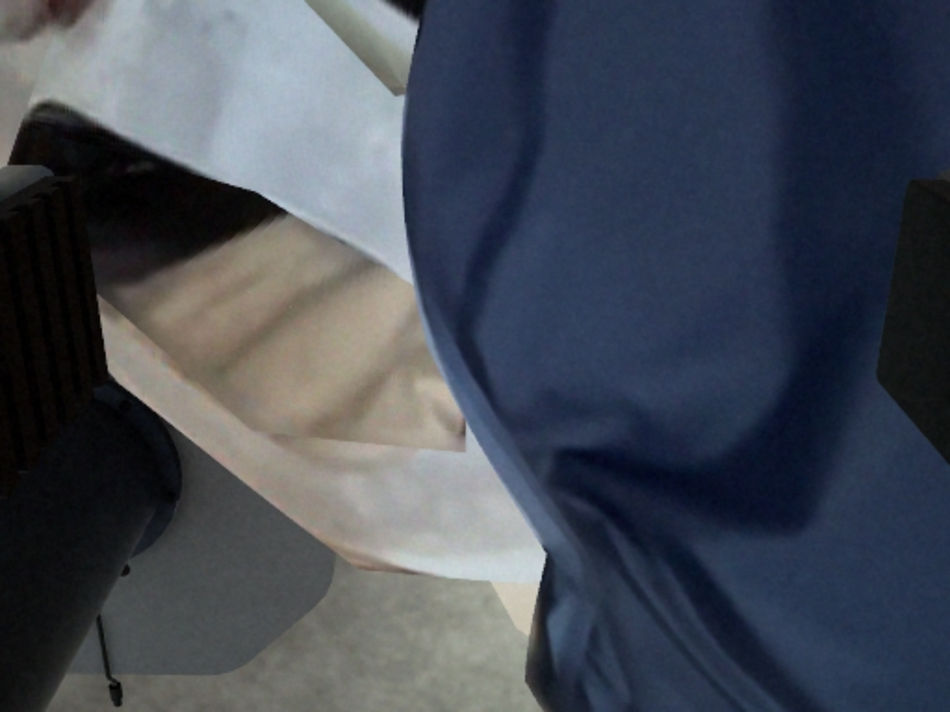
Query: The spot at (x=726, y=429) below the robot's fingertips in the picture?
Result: yes
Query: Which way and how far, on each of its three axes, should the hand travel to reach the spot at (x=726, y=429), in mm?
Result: 43 millimeters right, then 52 millimeters down, then 60 millimeters forward
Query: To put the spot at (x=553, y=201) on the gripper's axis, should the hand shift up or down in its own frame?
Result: down
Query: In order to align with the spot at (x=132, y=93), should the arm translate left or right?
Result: left
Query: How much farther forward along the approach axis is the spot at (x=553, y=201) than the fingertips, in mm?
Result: about 110 millimeters
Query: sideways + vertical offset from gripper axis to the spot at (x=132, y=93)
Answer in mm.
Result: 141 millimeters left, then 30 millimeters down
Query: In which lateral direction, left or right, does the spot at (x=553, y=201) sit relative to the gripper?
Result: right
